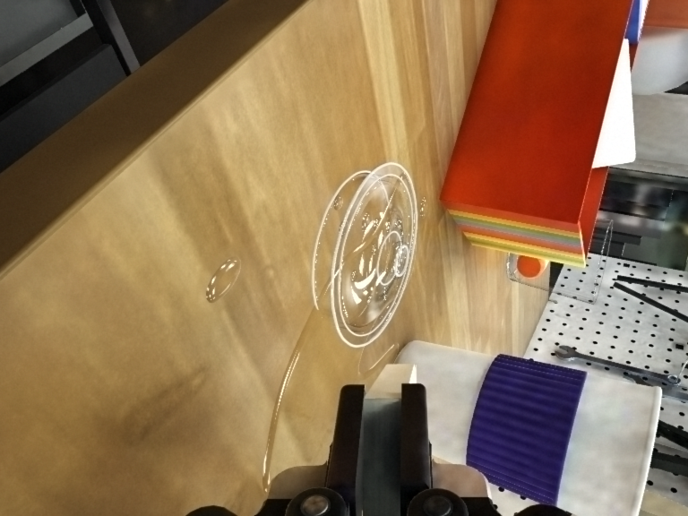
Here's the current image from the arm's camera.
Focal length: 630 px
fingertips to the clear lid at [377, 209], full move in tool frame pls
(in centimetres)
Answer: left: 0.8; up: 0.3; forward: 14.8
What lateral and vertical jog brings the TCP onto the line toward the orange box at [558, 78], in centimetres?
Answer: right: 10.9; up: 4.0
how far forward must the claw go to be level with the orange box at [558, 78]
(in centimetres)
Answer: 29.9
